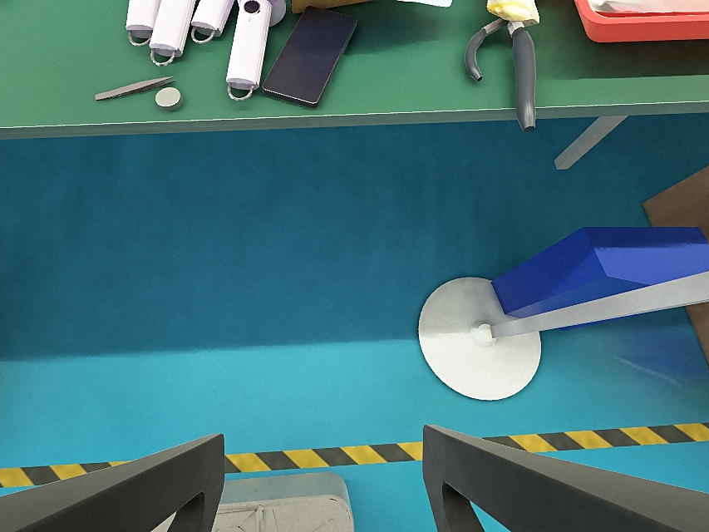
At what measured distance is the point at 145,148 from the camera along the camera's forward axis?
1202 mm

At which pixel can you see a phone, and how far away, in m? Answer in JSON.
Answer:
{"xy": [324, 49], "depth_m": 0.431}

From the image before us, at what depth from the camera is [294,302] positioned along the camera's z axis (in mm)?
1060

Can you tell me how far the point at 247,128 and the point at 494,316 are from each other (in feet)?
3.04

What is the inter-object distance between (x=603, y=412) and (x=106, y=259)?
1624 millimetres

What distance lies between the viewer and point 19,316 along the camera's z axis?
3.155 feet

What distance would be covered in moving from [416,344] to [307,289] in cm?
38.5

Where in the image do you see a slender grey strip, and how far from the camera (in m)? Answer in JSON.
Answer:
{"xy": [121, 91], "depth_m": 0.389}

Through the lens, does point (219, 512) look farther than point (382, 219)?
No

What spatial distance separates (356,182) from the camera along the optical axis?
1.23 m

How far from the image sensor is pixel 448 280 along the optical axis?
1.13 metres

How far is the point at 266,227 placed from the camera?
1138mm

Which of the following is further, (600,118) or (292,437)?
(600,118)

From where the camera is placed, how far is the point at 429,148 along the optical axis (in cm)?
130.6

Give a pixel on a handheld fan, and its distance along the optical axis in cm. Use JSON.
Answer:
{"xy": [167, 44], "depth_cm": 39.5}

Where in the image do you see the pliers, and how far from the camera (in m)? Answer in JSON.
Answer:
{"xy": [525, 81], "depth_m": 0.414}

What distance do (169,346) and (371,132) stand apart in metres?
1.05

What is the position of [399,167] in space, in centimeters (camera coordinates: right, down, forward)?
(16.2, -37.1, 126.6)

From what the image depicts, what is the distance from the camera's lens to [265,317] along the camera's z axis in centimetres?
103.5

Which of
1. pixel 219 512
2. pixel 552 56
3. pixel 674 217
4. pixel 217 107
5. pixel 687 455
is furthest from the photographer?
pixel 674 217

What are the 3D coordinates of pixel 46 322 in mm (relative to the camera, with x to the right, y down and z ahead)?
(-975, 180, 964)
